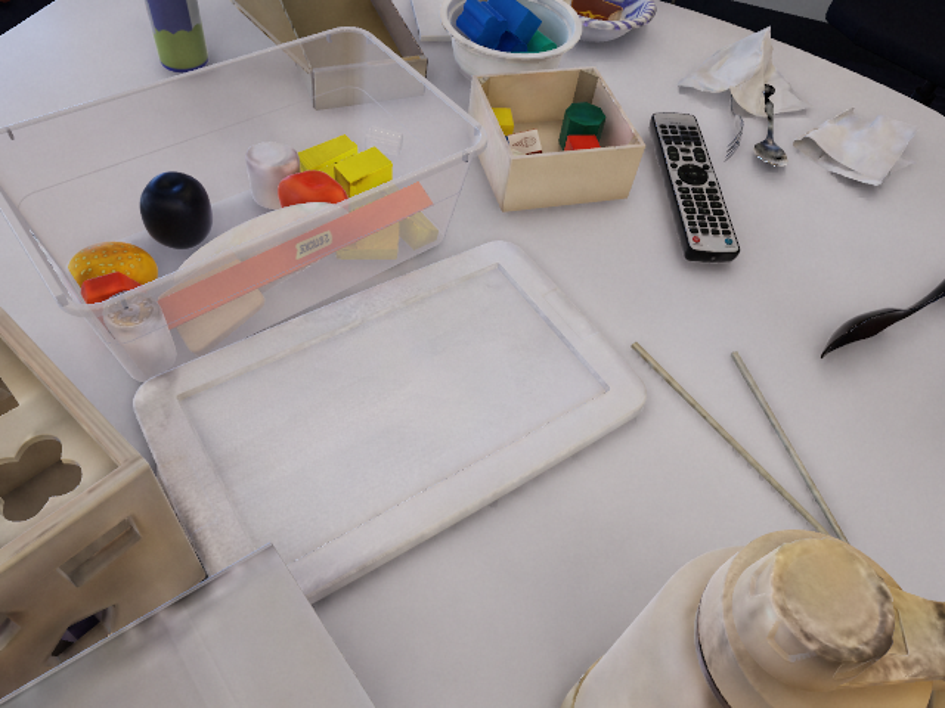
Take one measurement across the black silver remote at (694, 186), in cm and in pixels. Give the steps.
Physical size ~ 5.3 cm
Edge pixels: (667, 194), (717, 180)
Size in pixels = sqrt((717 - 667)**2 + (194 - 180)**2) = 52 px
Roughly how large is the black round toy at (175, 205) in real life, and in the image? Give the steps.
Physical size ~ 6.3 cm
Edge pixels: (175, 171), (175, 249)
Size in pixels = 249 - 171 = 78 px
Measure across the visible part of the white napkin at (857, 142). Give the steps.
Physical size ~ 11.6 cm
Edge pixels: (813, 128), (915, 162)
Size in pixels = sqrt((915 - 813)**2 + (162 - 128)**2) = 108 px
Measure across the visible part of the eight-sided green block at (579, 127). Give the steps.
Physical size ~ 4.0 cm
Edge pixels: (562, 124), (601, 132)
Size in pixels = sqrt((601 - 562)**2 + (132 - 124)**2) = 40 px
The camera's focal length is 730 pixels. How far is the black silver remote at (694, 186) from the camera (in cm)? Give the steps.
Depth = focal length * physical size / size in pixels = 730 * 5.3 / 52 = 74.4 cm
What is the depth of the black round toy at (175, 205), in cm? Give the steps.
Depth = focal length * physical size / size in pixels = 730 * 6.3 / 78 = 59.0 cm
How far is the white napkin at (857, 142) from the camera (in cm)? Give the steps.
Depth = focal length * physical size / size in pixels = 730 * 11.6 / 108 = 78.4 cm
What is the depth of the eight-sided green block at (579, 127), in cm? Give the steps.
Depth = focal length * physical size / size in pixels = 730 * 4.0 / 40 = 73.0 cm
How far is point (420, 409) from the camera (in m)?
0.541
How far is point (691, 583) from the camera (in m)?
0.275
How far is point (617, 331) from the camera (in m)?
0.617
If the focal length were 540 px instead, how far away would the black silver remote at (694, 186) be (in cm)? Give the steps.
Depth = focal length * physical size / size in pixels = 540 * 5.3 / 52 = 55.0 cm
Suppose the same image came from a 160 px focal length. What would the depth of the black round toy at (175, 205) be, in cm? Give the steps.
Depth = focal length * physical size / size in pixels = 160 * 6.3 / 78 = 12.9 cm
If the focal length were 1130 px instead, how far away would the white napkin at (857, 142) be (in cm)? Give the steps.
Depth = focal length * physical size / size in pixels = 1130 * 11.6 / 108 = 121.4 cm
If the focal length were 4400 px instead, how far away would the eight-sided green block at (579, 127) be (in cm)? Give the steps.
Depth = focal length * physical size / size in pixels = 4400 * 4.0 / 40 = 440.0 cm
